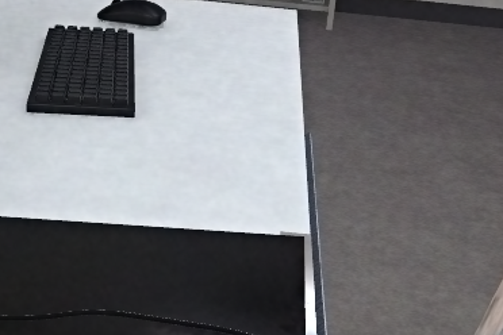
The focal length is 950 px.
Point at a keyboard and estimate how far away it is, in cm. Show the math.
Pixel: (87, 81)
Edge pixels: (36, 68), (134, 73)
Size in pixels = sqrt((134 - 36)^2 + (73 - 68)^2) = 98 px
Actual size: about 13.0 cm
Depth = focal length * actual size / size in pixels = 950 * 13.0 / 98 = 126.0 cm
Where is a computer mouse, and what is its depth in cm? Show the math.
Pixel: (134, 7)
Edge pixels: (105, 7), (166, 16)
Size in pixels = sqrt((166 - 105)^2 + (16 - 7)^2) = 62 px
Actual size: about 10.0 cm
Depth = focal length * actual size / size in pixels = 950 * 10.0 / 62 = 153.2 cm
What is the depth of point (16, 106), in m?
1.167
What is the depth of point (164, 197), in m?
0.967
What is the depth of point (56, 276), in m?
0.797
